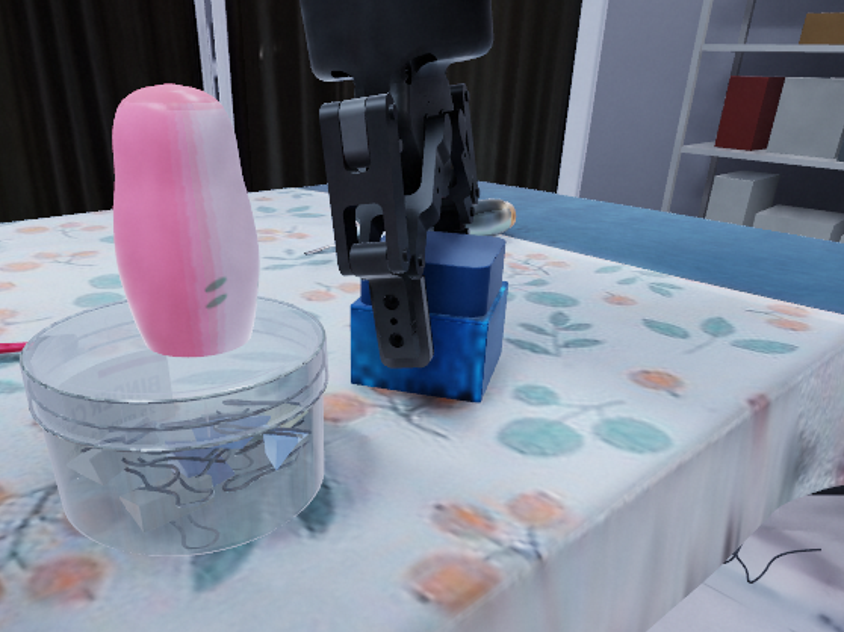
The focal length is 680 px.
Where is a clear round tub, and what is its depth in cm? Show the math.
Location: (214, 502)
Edges: (60, 498), (323, 468)
Size in pixels = √((323 − 60)² + (498 − 468)²) = 265 px
True size ≈ 8.2 cm
Distance from the camera = focal length × true size / size in pixels = 680 × 8.2 / 265 = 21.0 cm
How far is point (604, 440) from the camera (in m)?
0.278
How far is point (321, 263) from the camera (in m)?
0.505
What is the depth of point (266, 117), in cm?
114.5
